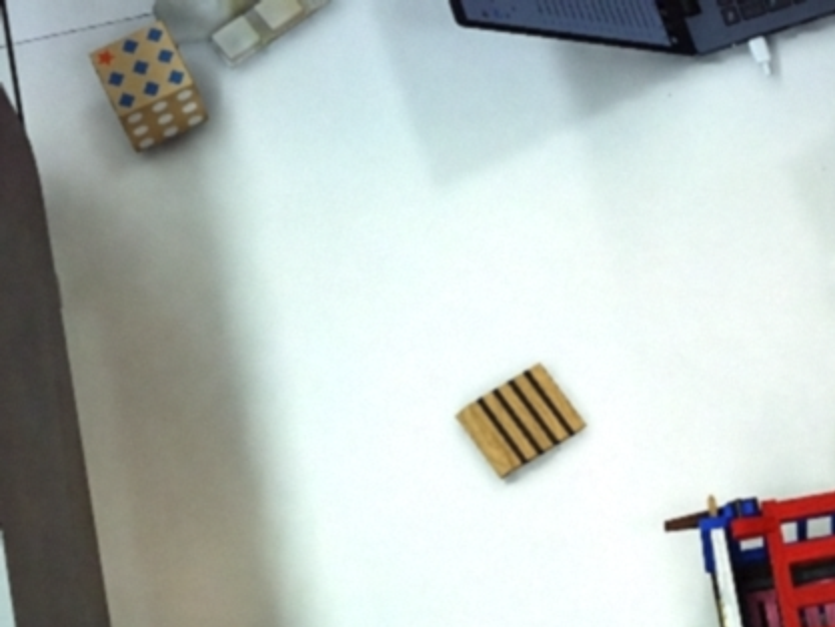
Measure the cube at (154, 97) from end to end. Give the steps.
Real span ≈ 7.7 cm
Endpoints: (125, 36), (173, 136)
Span in pixels = √((173 − 125)² + (136 − 36)²) = 111 px
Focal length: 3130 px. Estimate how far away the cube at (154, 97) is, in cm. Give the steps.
Depth = focal length × real span / span in pixels = 3130 × 7.7 / 111 = 217.1 cm
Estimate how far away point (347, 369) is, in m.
2.127
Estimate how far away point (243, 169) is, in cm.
218.7
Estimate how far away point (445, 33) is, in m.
2.216
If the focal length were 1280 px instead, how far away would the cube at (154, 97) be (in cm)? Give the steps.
Depth = focal length × real span / span in pixels = 1280 × 7.7 / 111 = 88.8 cm
